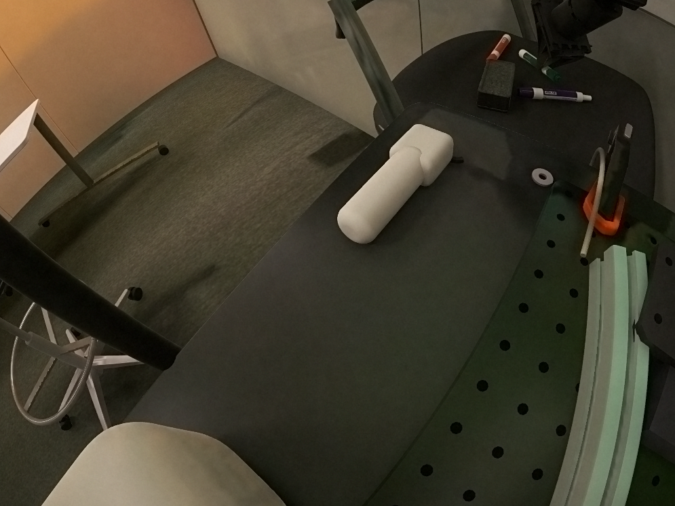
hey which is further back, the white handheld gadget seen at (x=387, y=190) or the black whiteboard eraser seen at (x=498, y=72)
The black whiteboard eraser
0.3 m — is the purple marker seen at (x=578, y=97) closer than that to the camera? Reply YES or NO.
NO
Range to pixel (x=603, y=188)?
Approximately 0.179 m
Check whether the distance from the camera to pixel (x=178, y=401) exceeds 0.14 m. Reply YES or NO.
YES
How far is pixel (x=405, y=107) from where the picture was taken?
Approximately 0.468 m
